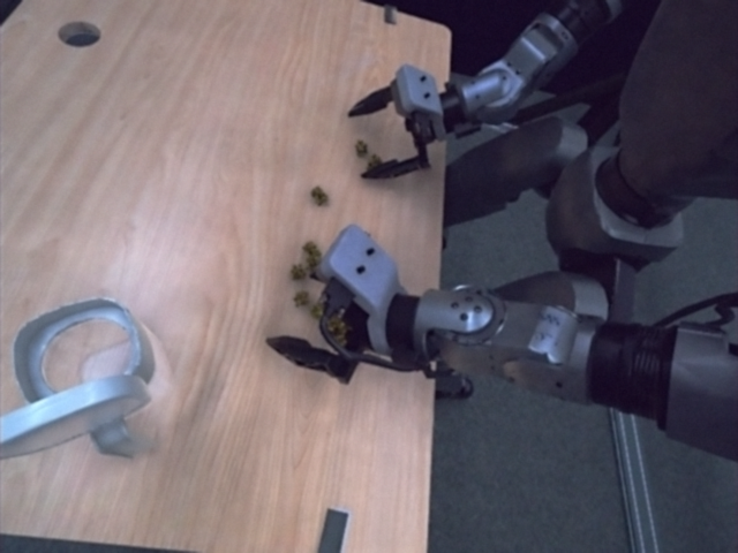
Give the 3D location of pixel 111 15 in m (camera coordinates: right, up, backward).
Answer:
(-0.357, 0.362, -0.549)

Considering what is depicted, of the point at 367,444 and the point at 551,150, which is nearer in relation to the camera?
the point at 367,444

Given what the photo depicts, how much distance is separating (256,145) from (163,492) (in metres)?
0.39

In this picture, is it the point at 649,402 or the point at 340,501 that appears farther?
the point at 340,501

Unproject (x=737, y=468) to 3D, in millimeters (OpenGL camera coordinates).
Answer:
(1073, -559, -1153)

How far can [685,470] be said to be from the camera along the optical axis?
1117mm

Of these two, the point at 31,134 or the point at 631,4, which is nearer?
the point at 31,134

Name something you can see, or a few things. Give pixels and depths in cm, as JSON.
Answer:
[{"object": "clear jar", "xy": [98, 384], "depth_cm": 20.7}]

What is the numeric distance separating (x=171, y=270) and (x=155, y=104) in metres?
0.24

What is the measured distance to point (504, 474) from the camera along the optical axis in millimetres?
1012

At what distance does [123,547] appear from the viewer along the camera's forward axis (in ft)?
2.62

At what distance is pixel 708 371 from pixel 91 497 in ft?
1.45

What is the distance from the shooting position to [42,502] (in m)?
0.32

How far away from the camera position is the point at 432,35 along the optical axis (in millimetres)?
682

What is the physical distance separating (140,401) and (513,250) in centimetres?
126.0

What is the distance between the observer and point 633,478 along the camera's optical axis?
1055 mm

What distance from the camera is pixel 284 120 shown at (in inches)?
21.07

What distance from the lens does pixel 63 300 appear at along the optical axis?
0.39 meters
